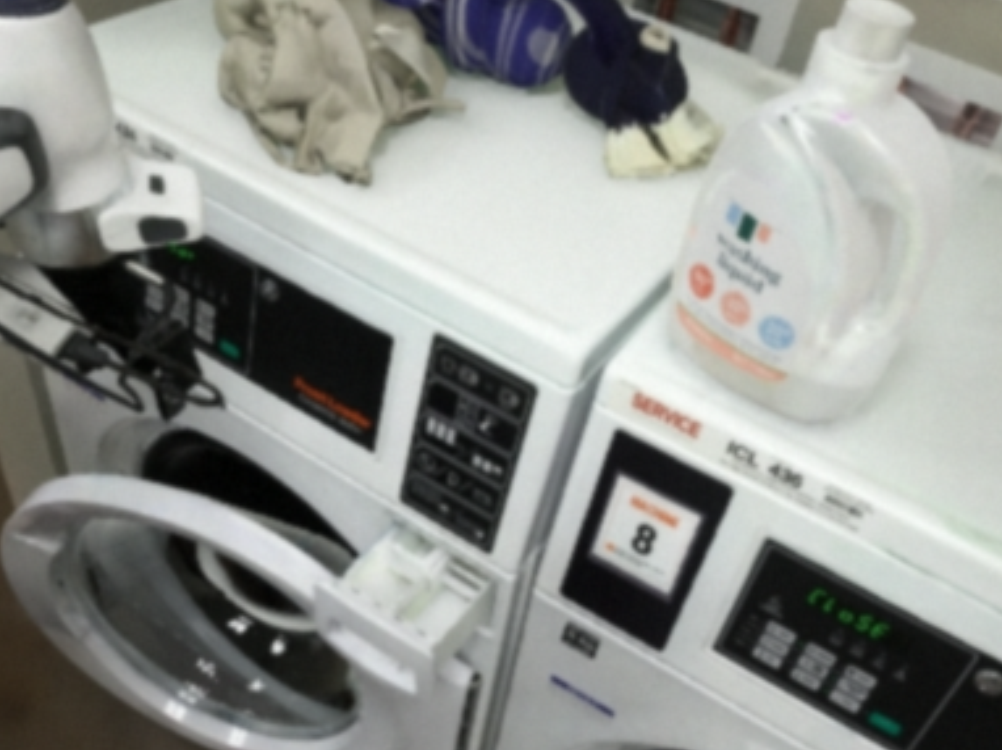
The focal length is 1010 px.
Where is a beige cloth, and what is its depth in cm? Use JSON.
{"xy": [287, 35], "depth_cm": 94.5}
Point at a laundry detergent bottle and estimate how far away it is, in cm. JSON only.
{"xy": [866, 161], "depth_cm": 66.6}
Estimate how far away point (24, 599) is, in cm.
124.4
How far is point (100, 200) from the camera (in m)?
0.669
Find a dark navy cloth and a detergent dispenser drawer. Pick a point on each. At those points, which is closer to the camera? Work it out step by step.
Dark navy cloth: at (628, 79), depth ≈ 102.6 cm
Detergent dispenser drawer: at (379, 633), depth ≈ 92.3 cm
Compare the depths: 92.3 < 102.6
Closer to the camera: detergent dispenser drawer
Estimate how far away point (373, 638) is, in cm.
93.3
